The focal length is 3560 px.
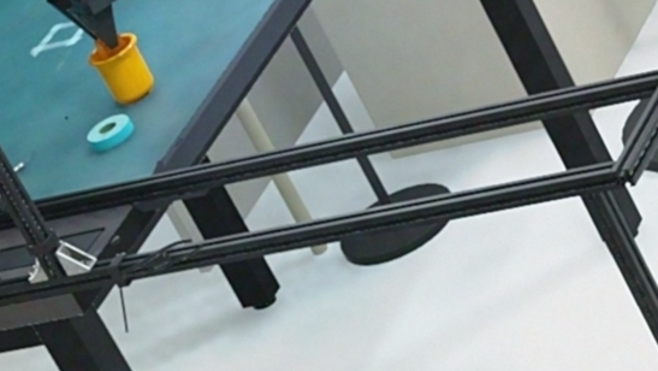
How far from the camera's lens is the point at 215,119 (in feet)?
12.795

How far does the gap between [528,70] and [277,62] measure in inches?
36.93

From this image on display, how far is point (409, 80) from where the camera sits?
5.237 m

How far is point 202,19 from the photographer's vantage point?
13.472 ft

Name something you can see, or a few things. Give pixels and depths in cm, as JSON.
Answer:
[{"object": "orange cup", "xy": [126, 75], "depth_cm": 396.8}]

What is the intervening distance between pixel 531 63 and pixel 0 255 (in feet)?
3.564

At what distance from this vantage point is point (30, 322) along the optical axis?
12.118 ft

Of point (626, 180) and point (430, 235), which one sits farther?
point (430, 235)

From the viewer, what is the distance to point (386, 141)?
3581 mm

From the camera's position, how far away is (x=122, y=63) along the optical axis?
3.961m

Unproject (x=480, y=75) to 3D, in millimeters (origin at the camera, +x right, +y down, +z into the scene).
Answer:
(220, -160, 5181)

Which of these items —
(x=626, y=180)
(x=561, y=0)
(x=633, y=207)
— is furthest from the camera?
(x=561, y=0)

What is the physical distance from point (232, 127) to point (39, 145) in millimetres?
1415

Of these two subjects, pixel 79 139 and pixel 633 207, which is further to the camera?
pixel 633 207

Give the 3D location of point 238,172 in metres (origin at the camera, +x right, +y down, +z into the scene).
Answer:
(-0.093, -0.013, 3.684)

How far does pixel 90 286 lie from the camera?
3.629 m

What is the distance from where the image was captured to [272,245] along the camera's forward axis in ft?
11.499

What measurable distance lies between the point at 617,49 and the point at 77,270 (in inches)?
70.25
